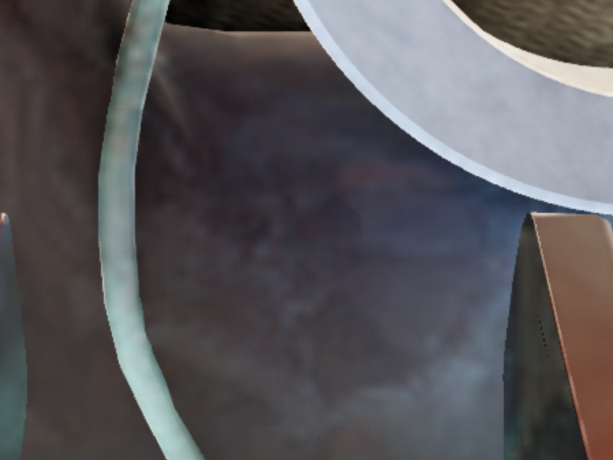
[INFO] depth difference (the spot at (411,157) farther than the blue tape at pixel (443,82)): 3.3 centimeters.
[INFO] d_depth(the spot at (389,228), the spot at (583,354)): 11.1 centimeters.
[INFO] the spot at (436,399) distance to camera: 21.6 centimeters.
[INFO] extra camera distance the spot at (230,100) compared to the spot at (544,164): 4.4 centimeters.
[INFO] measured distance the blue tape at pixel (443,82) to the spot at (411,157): 3.4 centimeters.
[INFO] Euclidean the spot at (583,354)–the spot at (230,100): 13.6 centimeters.
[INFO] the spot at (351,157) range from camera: 23.0 centimeters.
